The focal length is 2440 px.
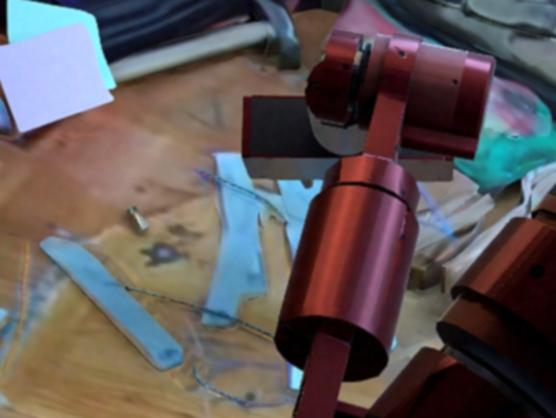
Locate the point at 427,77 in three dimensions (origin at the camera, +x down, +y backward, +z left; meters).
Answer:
(-0.078, -1.458, -0.089)

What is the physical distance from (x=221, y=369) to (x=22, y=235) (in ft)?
0.74

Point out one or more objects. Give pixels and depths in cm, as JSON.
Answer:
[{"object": "light blue template", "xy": [234, 278], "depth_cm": 183.0}, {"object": "light blue strip", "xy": [114, 293], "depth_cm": 182.1}]

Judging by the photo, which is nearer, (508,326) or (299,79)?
(508,326)

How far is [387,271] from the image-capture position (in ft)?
4.53

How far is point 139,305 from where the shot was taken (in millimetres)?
1808

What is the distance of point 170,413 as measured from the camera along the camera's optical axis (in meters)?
1.72

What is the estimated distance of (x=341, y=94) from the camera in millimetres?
1465

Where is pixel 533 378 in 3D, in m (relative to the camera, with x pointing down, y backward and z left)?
(0.067, -0.963, -0.100)

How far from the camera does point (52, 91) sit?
1.99 metres

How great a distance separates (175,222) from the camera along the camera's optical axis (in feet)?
6.22

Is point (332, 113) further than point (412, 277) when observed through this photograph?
No

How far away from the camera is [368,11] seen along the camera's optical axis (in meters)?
2.01

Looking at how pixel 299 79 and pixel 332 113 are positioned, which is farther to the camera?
pixel 299 79

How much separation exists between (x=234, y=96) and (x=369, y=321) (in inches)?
27.41

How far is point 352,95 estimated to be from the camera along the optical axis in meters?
1.48

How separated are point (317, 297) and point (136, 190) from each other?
58.8 centimetres

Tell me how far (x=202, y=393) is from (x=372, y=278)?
38.6 cm
